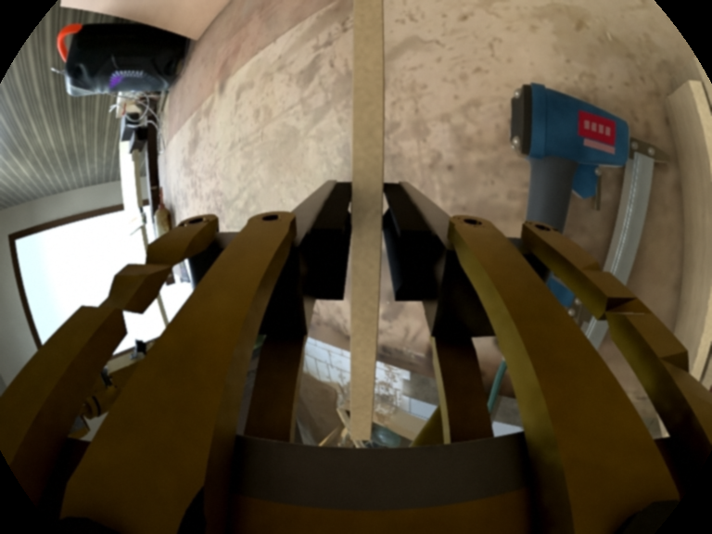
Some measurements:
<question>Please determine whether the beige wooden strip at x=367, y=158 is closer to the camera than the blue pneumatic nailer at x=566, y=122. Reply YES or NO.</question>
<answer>YES</answer>
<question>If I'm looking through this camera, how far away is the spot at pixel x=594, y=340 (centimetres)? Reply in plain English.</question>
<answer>I'd estimate 17.3 centimetres.</answer>
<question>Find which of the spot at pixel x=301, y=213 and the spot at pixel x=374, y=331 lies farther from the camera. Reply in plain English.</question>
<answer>The spot at pixel x=374, y=331, I'd say.</answer>
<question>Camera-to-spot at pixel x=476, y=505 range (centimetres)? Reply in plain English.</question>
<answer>Roughly 1.3 centimetres.</answer>
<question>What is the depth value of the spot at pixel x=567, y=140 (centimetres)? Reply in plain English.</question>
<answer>I'd say 13.6 centimetres.</answer>
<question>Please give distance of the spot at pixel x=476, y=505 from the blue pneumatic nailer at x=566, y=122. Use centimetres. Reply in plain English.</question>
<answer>That's roughly 21.4 centimetres.</answer>
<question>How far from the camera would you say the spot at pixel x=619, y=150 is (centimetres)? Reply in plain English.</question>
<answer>Approximately 11.9 centimetres.</answer>
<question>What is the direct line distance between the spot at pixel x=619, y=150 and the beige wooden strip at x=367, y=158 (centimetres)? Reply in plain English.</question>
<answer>Around 18.7 centimetres.</answer>
